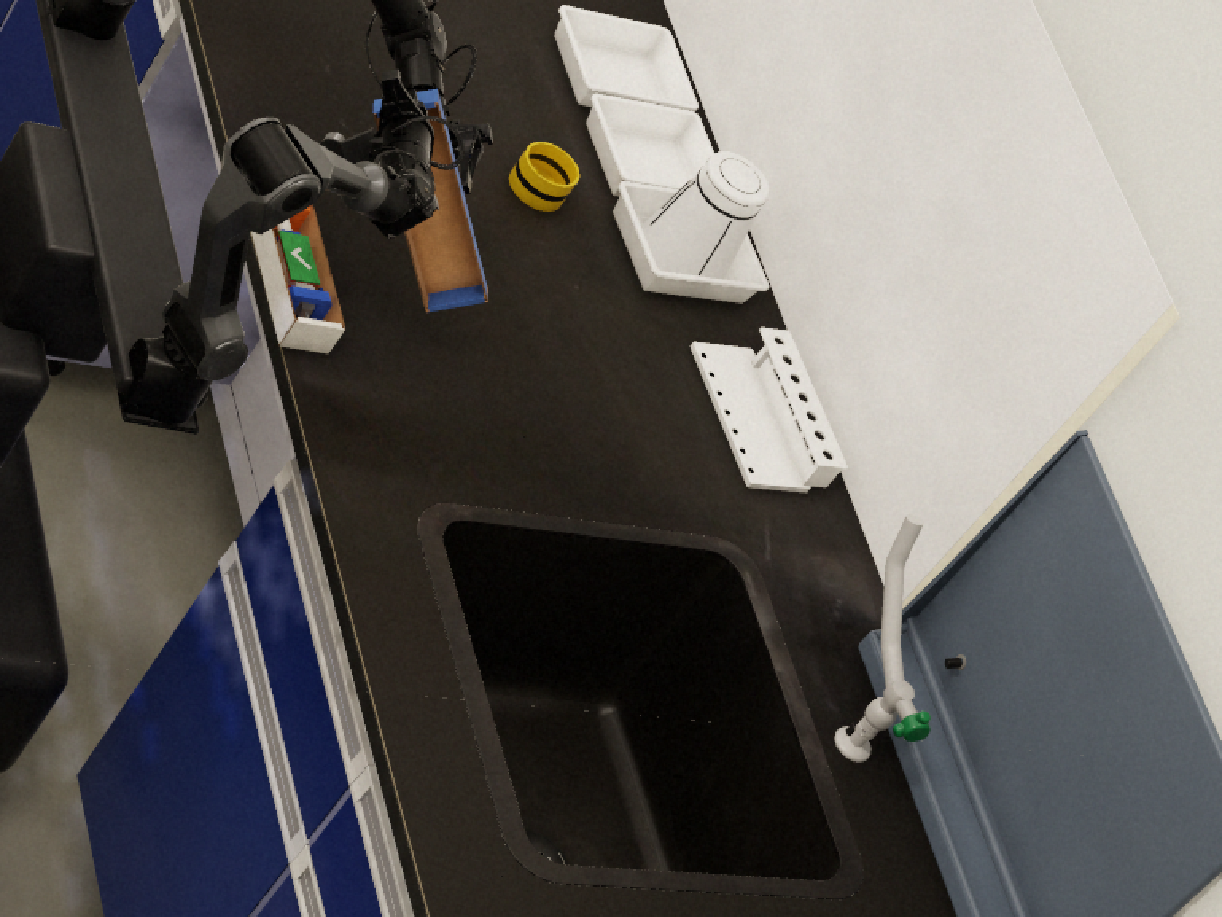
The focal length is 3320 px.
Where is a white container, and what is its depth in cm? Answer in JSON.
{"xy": [735, 182], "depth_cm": 443.3}
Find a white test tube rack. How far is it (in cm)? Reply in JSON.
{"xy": [761, 440], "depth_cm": 437.7}
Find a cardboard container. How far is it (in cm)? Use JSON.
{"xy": [301, 328], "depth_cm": 402.4}
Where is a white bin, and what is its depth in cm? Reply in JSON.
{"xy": [651, 152], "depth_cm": 468.3}
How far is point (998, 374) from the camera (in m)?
4.174
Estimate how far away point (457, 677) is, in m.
3.831
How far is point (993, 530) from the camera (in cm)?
412.9
